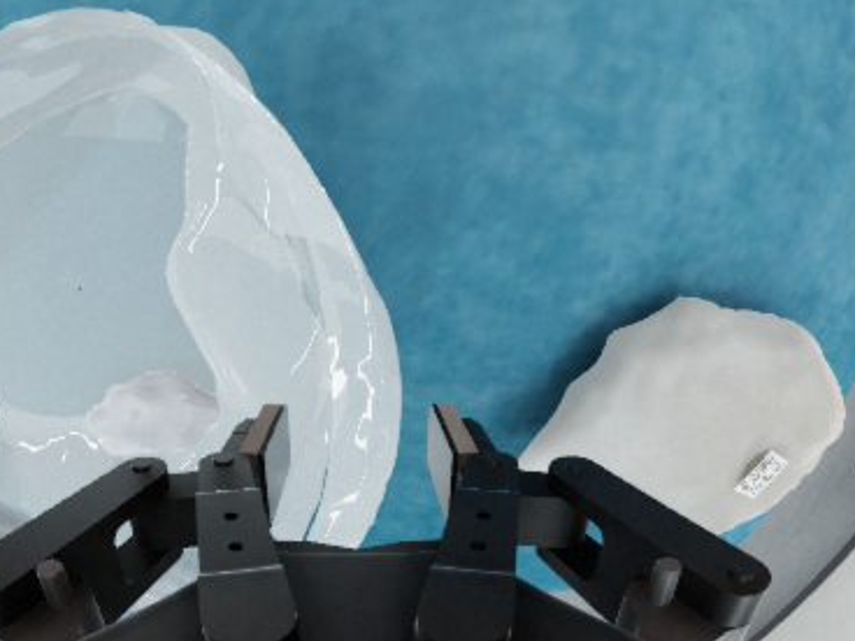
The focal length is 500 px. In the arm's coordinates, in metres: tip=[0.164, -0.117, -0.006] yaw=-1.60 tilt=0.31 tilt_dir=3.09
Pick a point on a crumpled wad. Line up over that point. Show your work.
Crumpled wad: at (135, 414)
Spot straight below the gripper: (359, 410)
Error right in the image ≈ -0.131 m
Error up in the image ≈ -0.076 m
Image right, in the arm's axes = (cos(yaw), sin(yaw)) = (cos(-1.60), sin(-1.60)) = (-0.029, -1.000)
Image up, in the arm's axes = (-sin(yaw), cos(yaw)) = (1.000, -0.029)
Move = error right · image right + error up · image up = -0.131 · (-0.029, -1.000) + (-0.076) · (1.000, -0.029) = (-0.072, 0.133) m
Goal = tip + move = (0.164, -0.117) + (-0.072, 0.133) = (0.092, 0.016) m
Distance to move = √((-0.072)² + 0.133²) = 0.151 m
Lined up before the move (within 0.02 m)? 0.151 ≥ 0.02, so no
